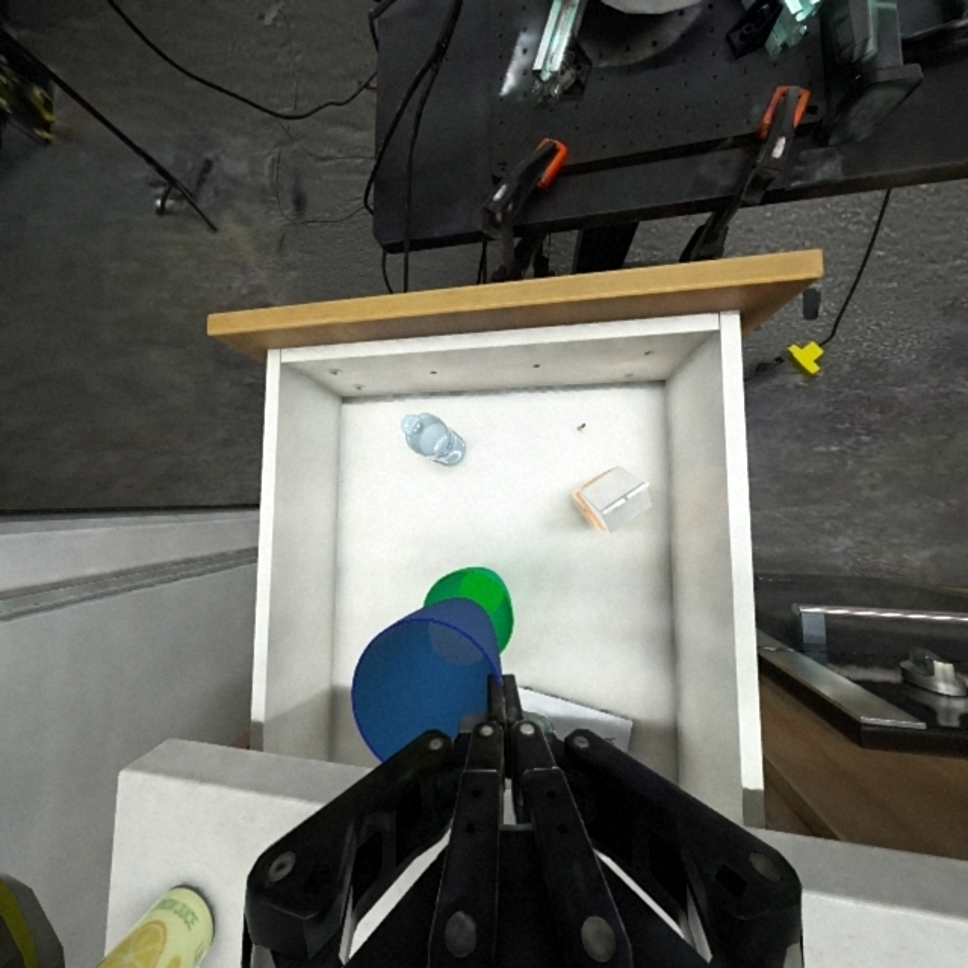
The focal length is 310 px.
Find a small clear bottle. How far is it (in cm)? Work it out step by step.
Position in the image: (419, 437)
Edges: (424, 456), (441, 419)
Size in the image = √((441 - 424)² + (456 - 419)²) = 41 px
Real size ≈ 3.5 cm
Depth = focal length · real size / size in the image = 310 · 3.5 / 41 = 26.5 cm
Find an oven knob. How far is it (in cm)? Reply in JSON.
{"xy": [932, 678], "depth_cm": 29.0}
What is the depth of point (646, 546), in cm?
31.1
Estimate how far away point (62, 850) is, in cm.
22.8
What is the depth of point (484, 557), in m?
0.336
